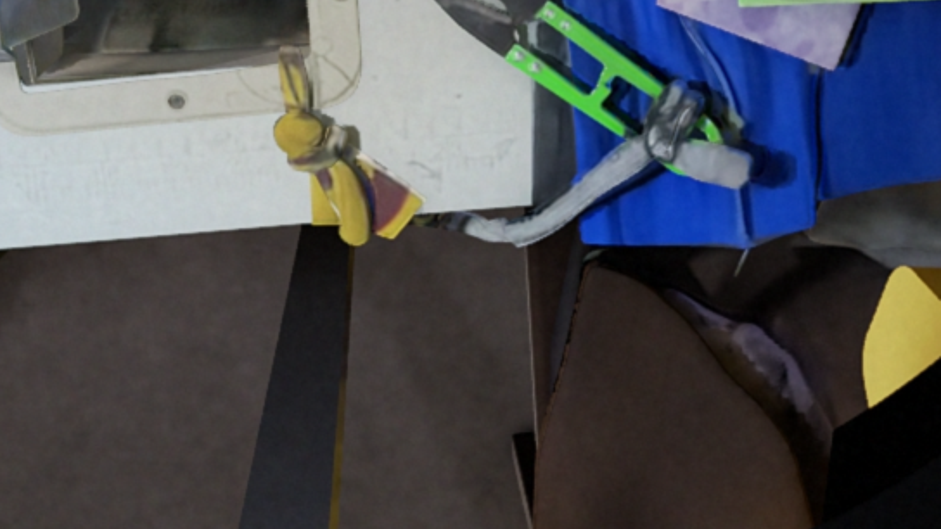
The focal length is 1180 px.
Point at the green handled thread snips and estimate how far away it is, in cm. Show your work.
Position in the image: (483, 19)
Edges: (518, 69), (559, 7)
Apparent size = √((559 - 518)² + (69 - 7)²) = 74 px
Actual size ≈ 2.5 cm
Depth = focal length · actual size / apparent size = 1180 · 2.5 / 74 = 39.9 cm
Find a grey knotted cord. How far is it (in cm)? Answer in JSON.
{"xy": [632, 154], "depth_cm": 40.4}
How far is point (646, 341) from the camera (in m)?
0.623
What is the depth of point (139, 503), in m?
1.277
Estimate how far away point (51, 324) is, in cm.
122.8
